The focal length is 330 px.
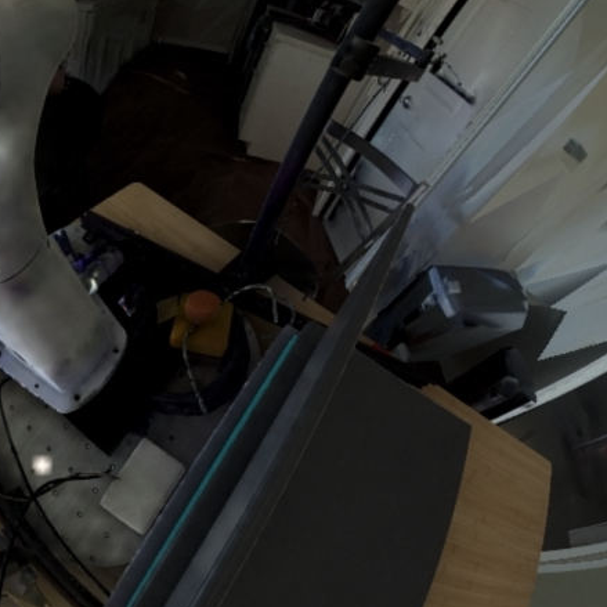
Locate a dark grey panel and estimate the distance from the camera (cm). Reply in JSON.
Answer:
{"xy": [343, 526], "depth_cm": 27.8}

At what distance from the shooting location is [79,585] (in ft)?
0.706

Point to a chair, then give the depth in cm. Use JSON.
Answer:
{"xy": [396, 173], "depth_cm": 89.2}

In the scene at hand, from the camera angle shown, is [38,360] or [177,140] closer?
[38,360]

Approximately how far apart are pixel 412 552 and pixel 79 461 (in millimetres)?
411

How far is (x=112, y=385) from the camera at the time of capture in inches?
13.91

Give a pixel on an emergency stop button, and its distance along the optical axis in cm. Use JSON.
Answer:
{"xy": [212, 343], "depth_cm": 41.3}

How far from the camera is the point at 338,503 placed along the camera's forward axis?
0.953 feet

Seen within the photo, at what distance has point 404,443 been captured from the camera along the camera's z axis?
357 millimetres

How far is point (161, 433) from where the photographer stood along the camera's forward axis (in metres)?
0.374

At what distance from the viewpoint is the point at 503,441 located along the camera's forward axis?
23.19 inches

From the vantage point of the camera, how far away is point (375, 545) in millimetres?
274

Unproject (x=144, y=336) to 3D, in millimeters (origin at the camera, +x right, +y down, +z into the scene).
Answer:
(-214, 44, 405)

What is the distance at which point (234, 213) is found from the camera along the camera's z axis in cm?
177.2

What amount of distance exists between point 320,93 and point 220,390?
0.381 metres

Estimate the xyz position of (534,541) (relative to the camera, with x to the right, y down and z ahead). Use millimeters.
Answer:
(510, 540, 466)

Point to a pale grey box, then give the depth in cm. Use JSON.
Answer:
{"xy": [132, 495], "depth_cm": 29.4}

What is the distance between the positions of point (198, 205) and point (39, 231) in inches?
61.39

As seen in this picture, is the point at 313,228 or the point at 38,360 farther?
the point at 313,228

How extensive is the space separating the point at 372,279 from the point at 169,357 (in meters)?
0.330

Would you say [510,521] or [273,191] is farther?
[510,521]
